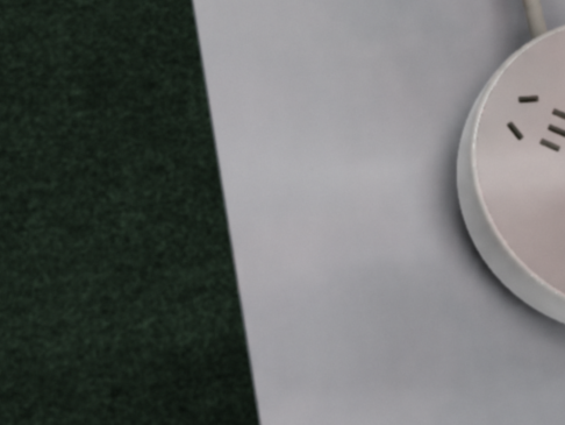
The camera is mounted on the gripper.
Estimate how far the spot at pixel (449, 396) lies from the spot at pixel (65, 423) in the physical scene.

66.7 centimeters

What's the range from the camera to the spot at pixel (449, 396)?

35.7 centimeters

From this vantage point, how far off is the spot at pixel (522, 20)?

40.4 centimeters

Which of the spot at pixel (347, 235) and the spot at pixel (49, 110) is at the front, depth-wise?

The spot at pixel (347, 235)

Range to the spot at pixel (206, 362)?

97.8 centimeters

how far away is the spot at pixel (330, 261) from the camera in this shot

37.0 centimeters

